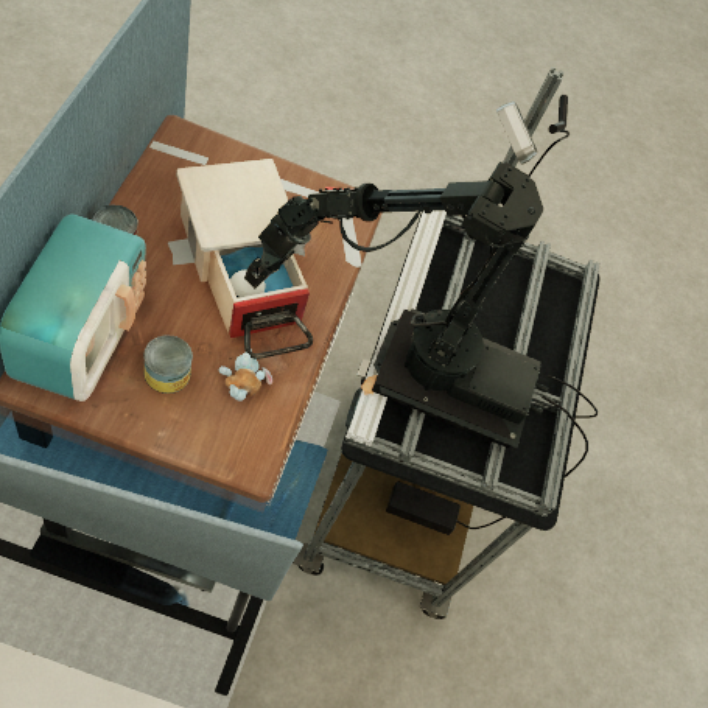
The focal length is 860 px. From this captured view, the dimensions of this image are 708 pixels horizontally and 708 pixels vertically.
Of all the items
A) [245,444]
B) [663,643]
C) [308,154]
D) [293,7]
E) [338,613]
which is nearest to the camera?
[245,444]

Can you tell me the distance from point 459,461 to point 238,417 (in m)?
0.341

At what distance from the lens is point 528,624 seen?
185.3 centimetres

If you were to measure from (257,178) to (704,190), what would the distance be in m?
1.852

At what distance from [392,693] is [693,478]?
95.0 centimetres

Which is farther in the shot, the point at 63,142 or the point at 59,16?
the point at 59,16

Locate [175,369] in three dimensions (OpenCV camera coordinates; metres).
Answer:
(-0.244, 0.022, 1.189)

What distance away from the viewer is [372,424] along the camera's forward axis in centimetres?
126.3

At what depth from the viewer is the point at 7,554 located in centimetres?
170.2

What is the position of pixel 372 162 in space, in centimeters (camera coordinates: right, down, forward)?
(5.3, -53.6, 243.5)

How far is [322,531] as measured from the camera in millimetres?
1607

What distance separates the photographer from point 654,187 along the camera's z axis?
2.635m

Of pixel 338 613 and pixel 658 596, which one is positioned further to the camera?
pixel 658 596

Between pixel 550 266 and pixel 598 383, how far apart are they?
774 millimetres

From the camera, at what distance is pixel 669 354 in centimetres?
231.8

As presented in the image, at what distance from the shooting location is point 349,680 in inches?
67.66

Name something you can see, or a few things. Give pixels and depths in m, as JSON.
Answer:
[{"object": "wooden drawer box", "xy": [229, 215], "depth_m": 1.277}, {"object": "pineapple can", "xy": [175, 374], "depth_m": 1.184}]

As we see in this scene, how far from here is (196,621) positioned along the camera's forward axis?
171.0 cm
